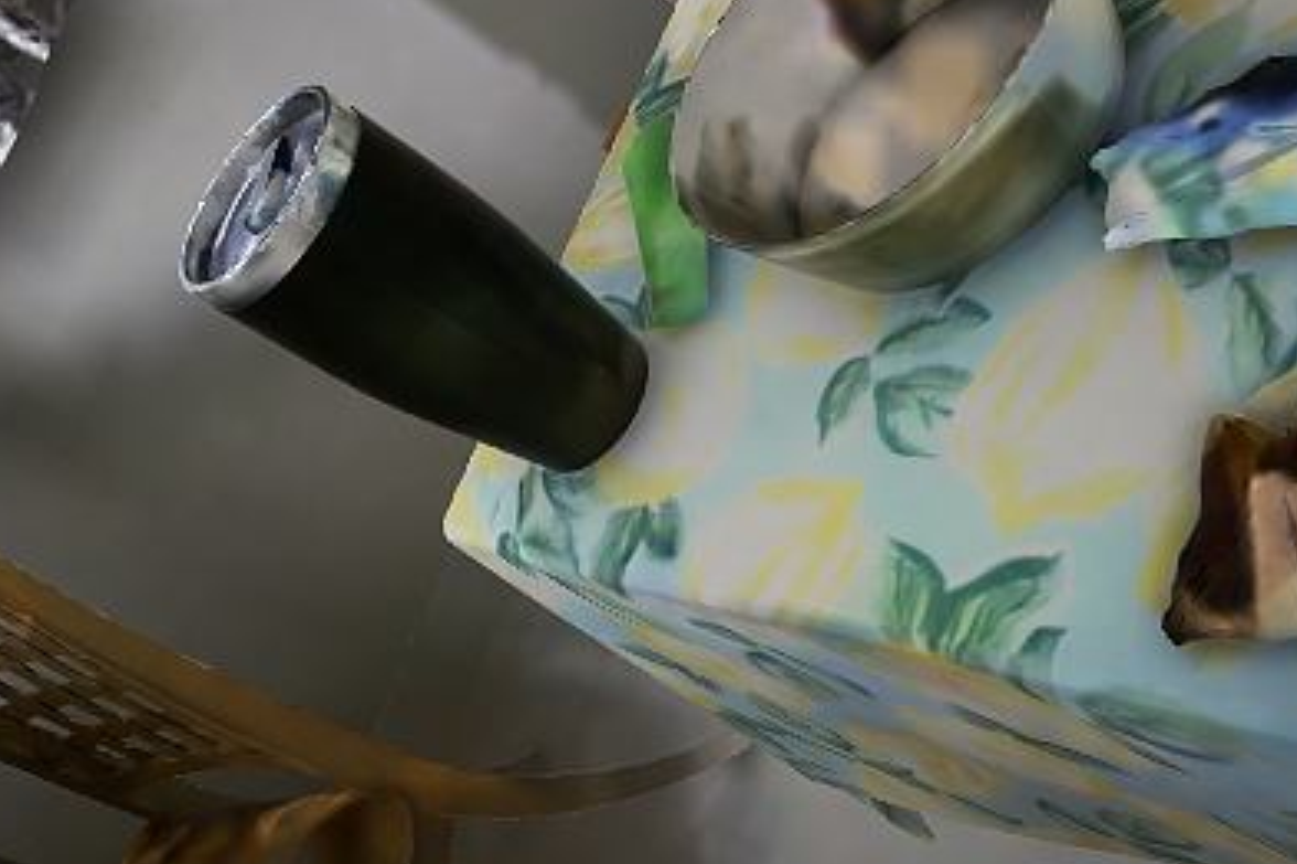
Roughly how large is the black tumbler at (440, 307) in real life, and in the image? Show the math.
Actual size ≈ 18.5 cm
Edge pixels: (222, 168), (628, 426)
Size in pixels = √((628 − 222)² + (426 − 168)²) = 481 px
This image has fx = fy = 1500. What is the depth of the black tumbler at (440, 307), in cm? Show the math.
Distance = focal length × actual size / size in pixels = 1500 × 18.5 / 481 = 57.7 cm
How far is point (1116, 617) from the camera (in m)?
0.386
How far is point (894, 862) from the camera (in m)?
1.289
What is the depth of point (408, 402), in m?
0.553
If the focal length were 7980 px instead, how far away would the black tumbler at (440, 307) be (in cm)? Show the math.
Distance = focal length × actual size / size in pixels = 7980 × 18.5 / 481 = 306.9 cm
